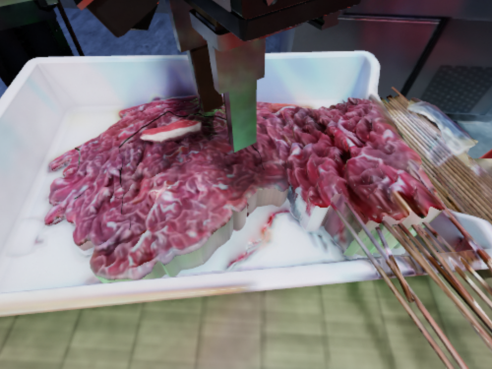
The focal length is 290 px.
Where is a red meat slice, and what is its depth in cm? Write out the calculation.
Location: (194, 126)
Opposite edges: (142, 139), (201, 123)
Span in the image = √((201 - 142)² + (139 - 123)²) = 61 px
Physical span ≈ 5.7 cm
Distance = focal length · physical span / span in the image = 290 · 5.7 / 61 = 27.1 cm
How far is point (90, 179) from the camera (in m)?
0.271
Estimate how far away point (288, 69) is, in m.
0.343
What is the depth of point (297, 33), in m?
1.027
